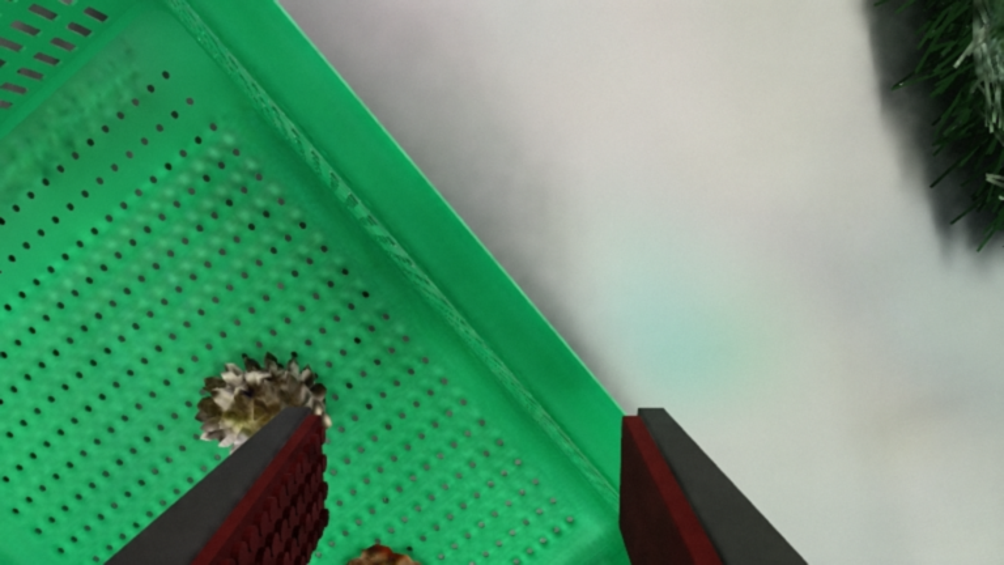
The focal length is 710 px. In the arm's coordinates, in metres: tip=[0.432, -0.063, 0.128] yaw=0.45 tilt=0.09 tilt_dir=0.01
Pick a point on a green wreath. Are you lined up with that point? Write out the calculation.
Green wreath: pixel (986, 59)
Going straight down, the gripper lands at: (458, 290)
Offset right in the image ≈ 0.163 m
Offset up in the image ≈ 0.083 m
Image right, in the arm's axes = (cos(yaw), sin(yaw)) = (cos(0.45), sin(0.45)) = (0.900, 0.435)
Image up, in the arm's axes = (-sin(yaw), cos(yaw)) = (-0.435, 0.900)
Move = offset right · image right + offset up · image up = 0.163 · (0.900, 0.435) + 0.083 · (-0.435, 0.900) = (0.111, 0.146) m
Goal = tip + move = (0.432, -0.063) + (0.111, 0.146) = (0.543, 0.083) m
Length of the move = √(0.111² + 0.146²) = 0.183 m
Lined up (within 0.02 m)? 0.183 ≥ 0.02, so no
